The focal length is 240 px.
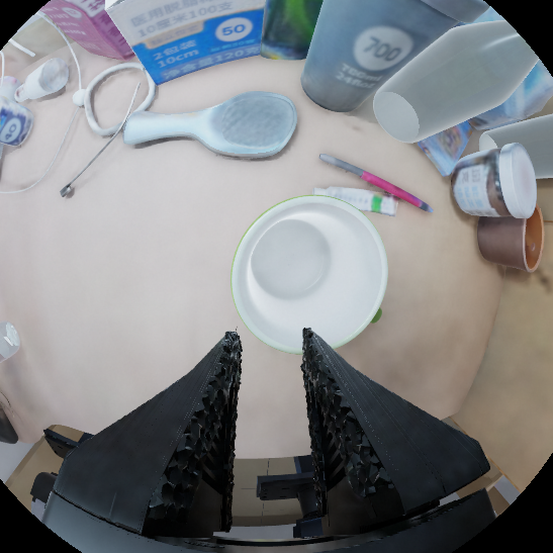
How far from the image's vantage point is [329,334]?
6.00 inches

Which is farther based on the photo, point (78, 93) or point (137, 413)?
point (78, 93)

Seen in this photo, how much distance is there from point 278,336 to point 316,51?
22.1cm

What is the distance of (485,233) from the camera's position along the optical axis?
0.756 feet

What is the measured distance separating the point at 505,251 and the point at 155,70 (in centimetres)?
45.3

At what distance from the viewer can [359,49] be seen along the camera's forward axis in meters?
0.098

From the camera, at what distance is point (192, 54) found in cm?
14.2

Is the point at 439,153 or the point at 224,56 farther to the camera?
the point at 439,153

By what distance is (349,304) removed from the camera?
0.536 feet

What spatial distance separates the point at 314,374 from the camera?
0.228 feet

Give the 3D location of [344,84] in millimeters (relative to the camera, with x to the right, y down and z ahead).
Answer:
(59, -160, 146)

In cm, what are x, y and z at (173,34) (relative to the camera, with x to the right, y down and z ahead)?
(-8.4, -20.0, 10.6)

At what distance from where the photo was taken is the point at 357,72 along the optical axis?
12.4cm

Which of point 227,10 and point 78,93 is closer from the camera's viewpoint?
point 227,10

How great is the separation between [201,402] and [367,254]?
0.438 feet

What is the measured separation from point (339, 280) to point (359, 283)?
0.034 metres

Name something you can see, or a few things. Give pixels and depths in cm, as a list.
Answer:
- pink pen (380, 183): 21.2 cm
- light blue hairbrush (258, 114): 17.4 cm
- brown jar (473, 191): 19.4 cm

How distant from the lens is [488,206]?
184mm
